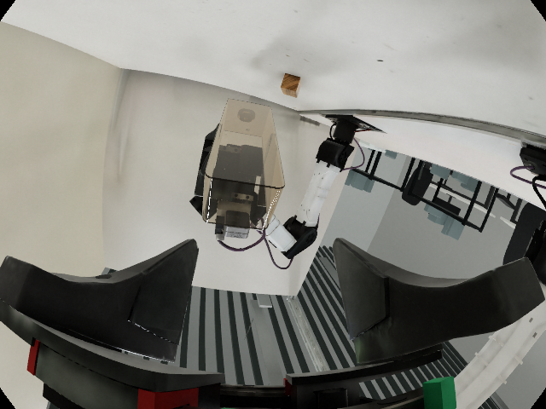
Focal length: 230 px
How far into the scene is the wood block near [290, 80], counting from the camera?
The camera sees the wood block near [290, 80] at a depth of 35.9 cm.
From this vantage point, how far off is the translucent plastic box near [234, 188]?
Along the camera's viewing axis, the translucent plastic box near [234, 188] is 20.2 cm out.
Estimate, in the real 3D scene, the distance from the wood block near [290, 80] to the translucent plastic box near [234, 188].
The estimated distance from the translucent plastic box near [234, 188] to the wood block near [290, 80] is 26.7 cm.
Looking at this photo, is the point at [480, 123] or the point at [477, 277] farther from where the picture was taken?
When the point at [480, 123] and the point at [477, 277] are compared by camera distance, the farther is the point at [480, 123].
Under 40 cm from the camera, the point at [196, 14]?
Yes.
Depth estimate for the point at [481, 86], please.
From the lens, the point at [481, 86] is about 12.0 cm away.
Seen from the camera, which is farther off, the point at [383, 118] or the point at [338, 32]?
Between the point at [338, 32] and the point at [383, 118], the one that lies farther from the camera is the point at [383, 118].
How far back from the lens is the point at [195, 14]?
The distance from the camera to the point at [195, 14] is 18.1 cm.
